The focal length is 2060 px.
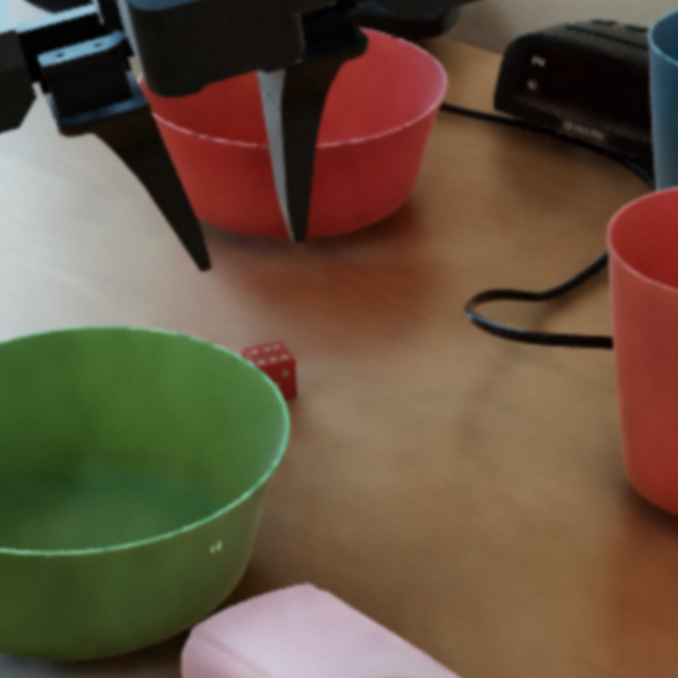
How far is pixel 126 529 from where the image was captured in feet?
2.055

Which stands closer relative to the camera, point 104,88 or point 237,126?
point 104,88

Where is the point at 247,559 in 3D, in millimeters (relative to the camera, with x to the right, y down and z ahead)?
(-26, 64, 596)

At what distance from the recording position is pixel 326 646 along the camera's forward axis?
0.527 metres

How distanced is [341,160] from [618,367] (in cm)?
18.1

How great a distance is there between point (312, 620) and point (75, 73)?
0.202m

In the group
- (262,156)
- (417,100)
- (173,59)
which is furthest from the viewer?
(417,100)

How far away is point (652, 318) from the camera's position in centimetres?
58.9

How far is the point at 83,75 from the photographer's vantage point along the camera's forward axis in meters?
0.646

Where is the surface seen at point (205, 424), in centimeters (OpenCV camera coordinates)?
(-4.1, 2.6, 63.6)

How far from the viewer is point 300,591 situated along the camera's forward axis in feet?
1.824

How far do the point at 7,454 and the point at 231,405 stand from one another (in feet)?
0.241

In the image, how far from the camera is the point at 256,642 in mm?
532

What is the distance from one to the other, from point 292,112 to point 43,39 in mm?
82

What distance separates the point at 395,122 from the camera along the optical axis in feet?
2.777

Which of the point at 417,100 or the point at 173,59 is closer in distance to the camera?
the point at 173,59

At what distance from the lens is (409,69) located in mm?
836

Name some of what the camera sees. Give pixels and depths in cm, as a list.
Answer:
- green bowl (45,555): 54.0 cm
